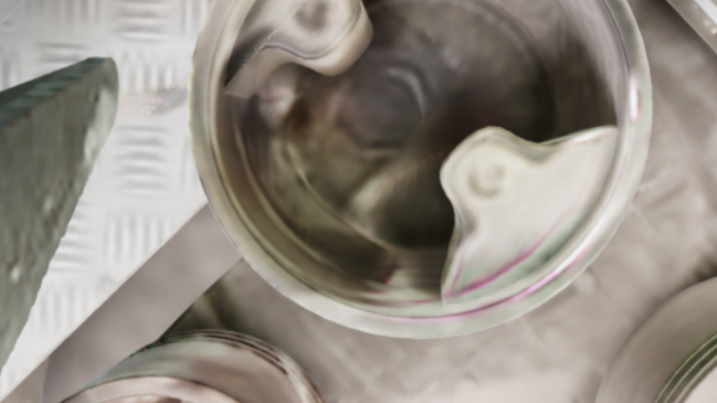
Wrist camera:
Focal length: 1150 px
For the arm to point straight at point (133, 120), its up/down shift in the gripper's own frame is 6.9 inches down.
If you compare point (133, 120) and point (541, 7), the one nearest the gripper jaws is point (541, 7).
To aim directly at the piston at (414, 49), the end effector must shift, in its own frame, down.
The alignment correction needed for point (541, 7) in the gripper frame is 0.4 inches right and 0.9 inches down.
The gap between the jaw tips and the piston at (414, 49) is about 4.3 inches.
